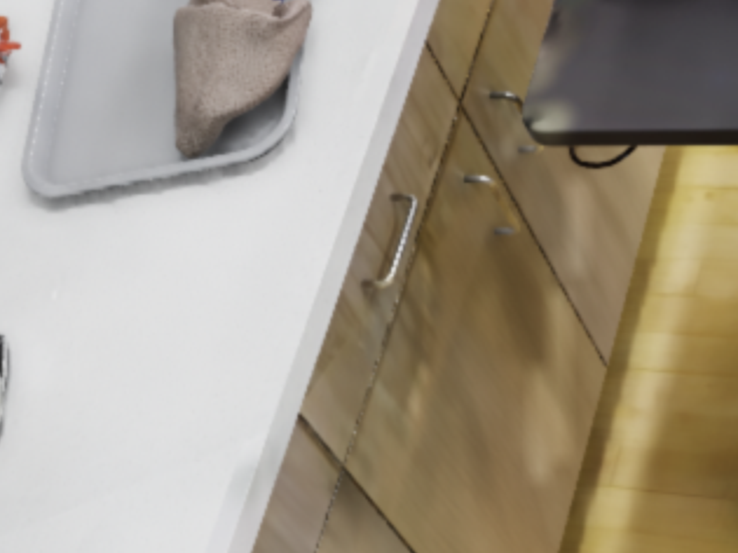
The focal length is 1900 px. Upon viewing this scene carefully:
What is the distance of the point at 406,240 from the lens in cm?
184.5

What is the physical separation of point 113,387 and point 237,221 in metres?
0.196

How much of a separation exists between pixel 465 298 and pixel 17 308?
49.4cm

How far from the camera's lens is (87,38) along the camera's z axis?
1994 mm

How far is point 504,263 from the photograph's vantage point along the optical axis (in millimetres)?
2135

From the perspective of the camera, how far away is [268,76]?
1.797 meters

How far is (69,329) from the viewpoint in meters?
1.781

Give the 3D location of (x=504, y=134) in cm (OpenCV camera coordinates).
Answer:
(14.7, -15.5, 211.9)

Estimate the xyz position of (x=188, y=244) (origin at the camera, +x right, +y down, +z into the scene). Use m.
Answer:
(-0.169, -0.030, 1.782)

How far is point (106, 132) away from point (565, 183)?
62.3 cm

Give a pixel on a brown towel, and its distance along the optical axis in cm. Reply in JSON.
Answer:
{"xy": [219, 41], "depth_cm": 180.4}

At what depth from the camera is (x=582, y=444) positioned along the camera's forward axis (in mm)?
2370

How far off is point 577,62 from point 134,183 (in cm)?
43.7

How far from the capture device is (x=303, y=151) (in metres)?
1.792

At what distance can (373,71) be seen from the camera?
1.813 m
